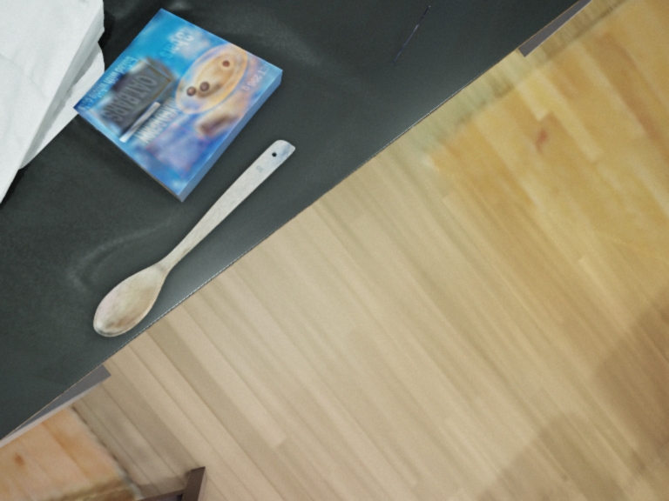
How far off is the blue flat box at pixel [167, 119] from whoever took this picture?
521 mm
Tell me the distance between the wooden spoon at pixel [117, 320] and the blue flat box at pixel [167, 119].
233 mm
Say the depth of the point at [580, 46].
1586 mm
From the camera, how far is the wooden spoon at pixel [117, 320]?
514 mm
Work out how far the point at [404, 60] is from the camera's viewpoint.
624 mm
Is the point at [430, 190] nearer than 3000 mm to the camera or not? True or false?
true
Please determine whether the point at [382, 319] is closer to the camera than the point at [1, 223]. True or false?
false
